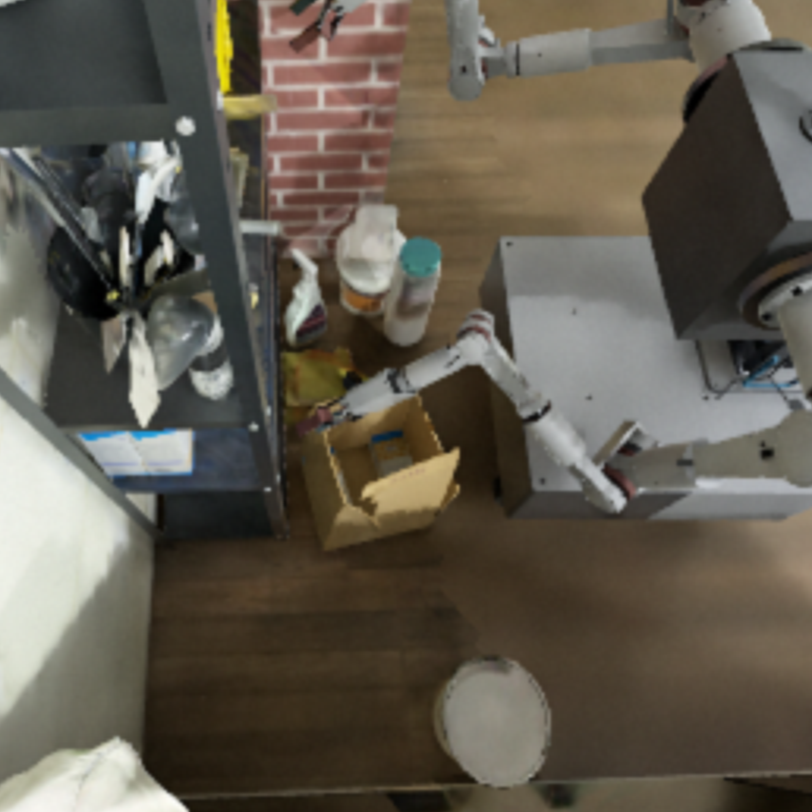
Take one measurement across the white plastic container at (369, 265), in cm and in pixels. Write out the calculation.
Real size ≈ 27.3 cm
Edges: (352, 310), (381, 205)
Apparent size = √((381 − 352)² + (310 − 205)²) = 109 px
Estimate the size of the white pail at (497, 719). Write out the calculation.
Real size ≈ 19.8 cm
Edges: (456, 761), (534, 683)
Apparent size = √((534 − 456)² + (761 − 683)²) = 110 px
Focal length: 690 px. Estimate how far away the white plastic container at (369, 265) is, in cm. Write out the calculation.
Depth = focal length × real size ÷ apparent size = 690 × 27.3 ÷ 109 = 172.8 cm
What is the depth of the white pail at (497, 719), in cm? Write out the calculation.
Depth = focal length × real size ÷ apparent size = 690 × 19.8 ÷ 110 = 124.2 cm
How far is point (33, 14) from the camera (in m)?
0.431
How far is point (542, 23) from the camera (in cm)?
230.8
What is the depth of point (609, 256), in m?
1.426
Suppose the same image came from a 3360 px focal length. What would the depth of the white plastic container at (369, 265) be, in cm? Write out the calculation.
Depth = focal length × real size ÷ apparent size = 3360 × 27.3 ÷ 109 = 841.5 cm
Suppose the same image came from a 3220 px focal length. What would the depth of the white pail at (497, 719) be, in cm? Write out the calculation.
Depth = focal length × real size ÷ apparent size = 3220 × 19.8 ÷ 110 = 579.6 cm
